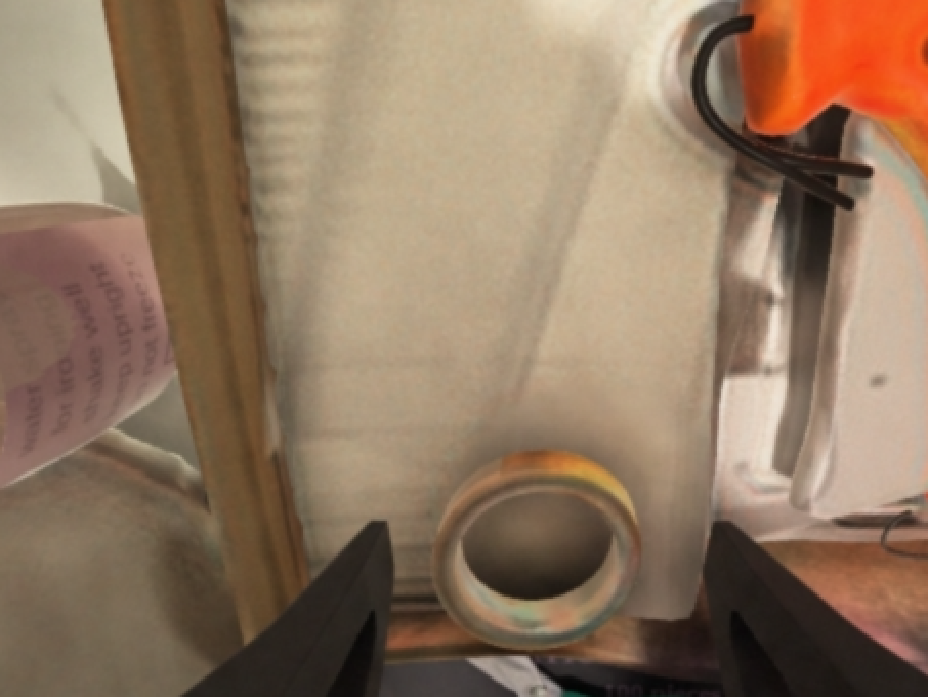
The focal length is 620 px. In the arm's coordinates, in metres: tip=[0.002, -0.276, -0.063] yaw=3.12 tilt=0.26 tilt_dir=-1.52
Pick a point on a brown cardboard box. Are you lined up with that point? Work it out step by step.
Brown cardboard box: at (195, 177)
Going straight down, the gripper lands at: (547, 497)
Offset right in the image ≈ -0.058 m
Offset up in the image ≈ 0.065 m
Image right, in the arm's axes = (cos(yaw), sin(yaw)) = (cos(3.12), sin(3.12)) = (-1.000, 0.022)
Image up, in the arm's axes = (-sin(yaw), cos(yaw)) = (-0.022, -1.000)
Move = offset right × image right + offset up × image up = -0.058 × (-1.000, 0.022) + 0.065 × (-0.022, -1.000) = (0.057, -0.066) m
Target = tip + move = (0.002, -0.276) + (0.057, -0.066) = (0.059, -0.342) m
Distance to move = √(0.057² + (-0.066)²) = 0.087 m
Lined up (within 0.02 m)? 0.087 ≥ 0.02, so no
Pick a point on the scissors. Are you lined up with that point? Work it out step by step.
Scissors: at (519, 677)
Going straight down, the gripper lands at: (547, 497)
Offset right in the image ≈ -0.006 m
Offset up in the image ≈ -0.089 m
Image right, in the arm's axes = (cos(yaw), sin(yaw)) = (cos(3.12), sin(3.12)) = (-1.000, 0.022)
Image up, in the arm's axes = (-sin(yaw), cos(yaw)) = (-0.022, -1.000)
Move = offset right × image right + offset up × image up = -0.006 × (-1.000, 0.022) + (-0.089) × (-0.022, -1.000) = (0.008, 0.089) m
Target = tip + move = (0.002, -0.276) + (0.008, 0.089) = (0.010, -0.187) m
Distance to move = √(0.008² + 0.089²) = 0.089 m
Lined up (within 0.02 m)? 0.089 ≥ 0.02, so no
